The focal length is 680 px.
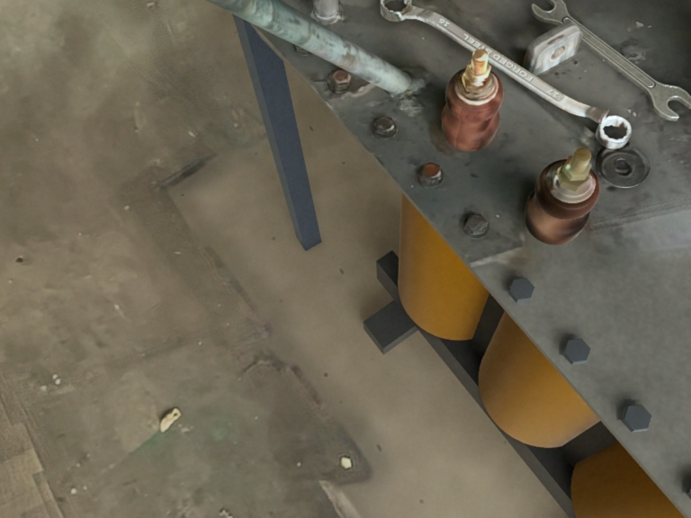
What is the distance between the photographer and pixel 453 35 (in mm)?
634

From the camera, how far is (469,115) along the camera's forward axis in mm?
556

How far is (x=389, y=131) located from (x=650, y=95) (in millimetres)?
239

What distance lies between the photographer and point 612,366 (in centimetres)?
52.2

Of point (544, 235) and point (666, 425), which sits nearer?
point (666, 425)

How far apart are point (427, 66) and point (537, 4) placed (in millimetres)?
132

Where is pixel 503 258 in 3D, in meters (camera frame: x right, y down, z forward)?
(0.131, 0.000, 0.563)

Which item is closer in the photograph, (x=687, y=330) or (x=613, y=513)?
(x=687, y=330)

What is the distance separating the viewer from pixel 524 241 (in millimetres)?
568

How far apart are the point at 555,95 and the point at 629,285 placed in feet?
0.60

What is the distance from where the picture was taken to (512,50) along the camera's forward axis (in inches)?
25.57

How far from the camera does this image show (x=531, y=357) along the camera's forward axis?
2.757 feet

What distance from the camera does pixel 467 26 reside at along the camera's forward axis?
665 mm

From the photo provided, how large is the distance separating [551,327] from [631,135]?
0.20 metres

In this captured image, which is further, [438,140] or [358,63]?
[438,140]

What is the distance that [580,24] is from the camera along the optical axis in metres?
0.65

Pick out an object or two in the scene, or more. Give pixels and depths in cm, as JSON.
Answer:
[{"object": "grey metal lug", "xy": [542, 55], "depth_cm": 61.1}, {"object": "silver ring spanner", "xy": [524, 78], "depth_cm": 61.6}, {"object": "long grey pipe", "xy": [303, 27], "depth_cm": 48.3}, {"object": "dark washer", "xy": [605, 162], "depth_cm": 58.9}, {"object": "silver open end wrench", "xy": [662, 93], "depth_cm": 61.4}, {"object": "small brown bushing", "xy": [565, 201], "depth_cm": 50.9}]

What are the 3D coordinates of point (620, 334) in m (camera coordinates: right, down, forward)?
(0.215, 0.059, 0.531)
